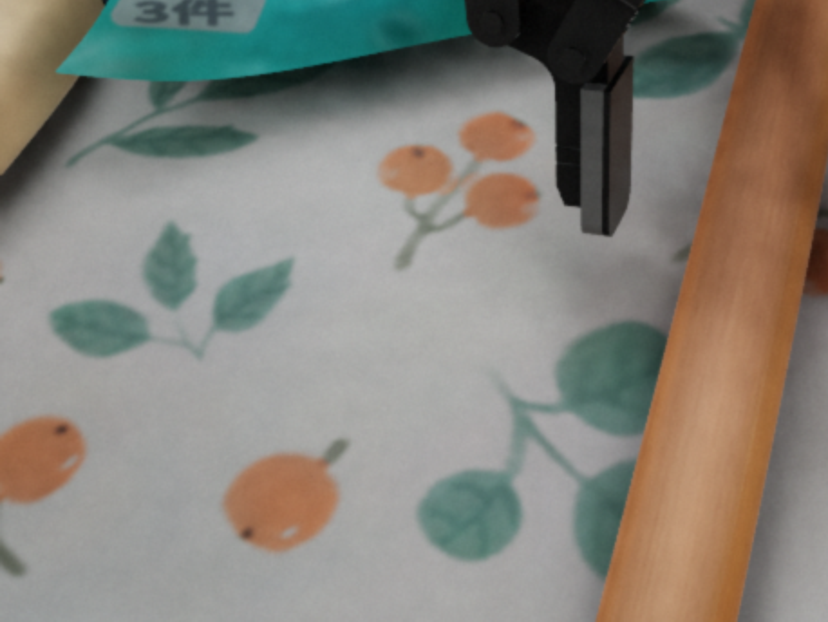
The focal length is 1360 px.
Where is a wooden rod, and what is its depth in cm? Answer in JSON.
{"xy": [682, 483], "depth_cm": 26.6}
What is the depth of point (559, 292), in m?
0.330
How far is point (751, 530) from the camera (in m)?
0.268
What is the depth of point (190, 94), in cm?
38.7
